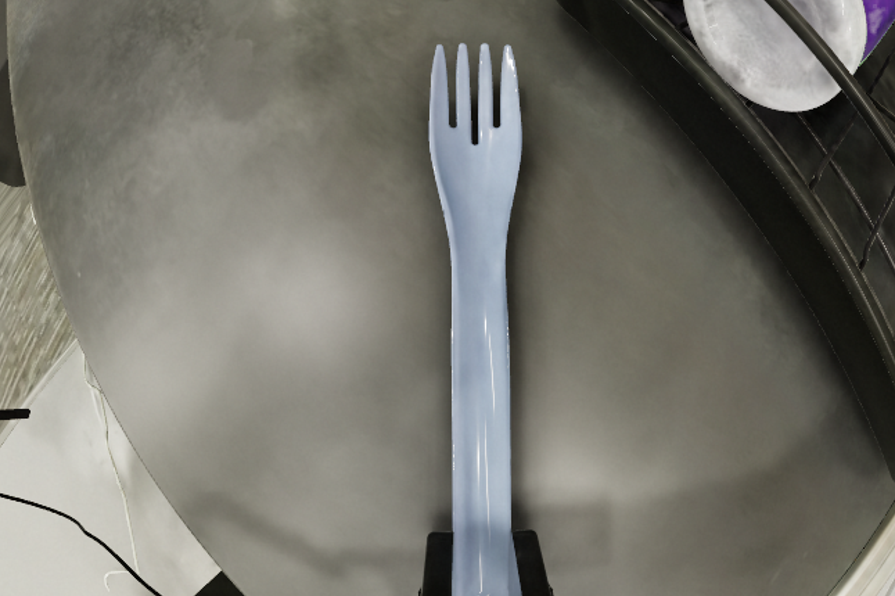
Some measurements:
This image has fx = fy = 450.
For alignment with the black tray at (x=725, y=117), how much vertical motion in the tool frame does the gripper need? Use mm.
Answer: 119 up
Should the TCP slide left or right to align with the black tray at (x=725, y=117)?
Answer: right
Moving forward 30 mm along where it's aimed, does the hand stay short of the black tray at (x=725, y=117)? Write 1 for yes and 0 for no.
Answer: 0
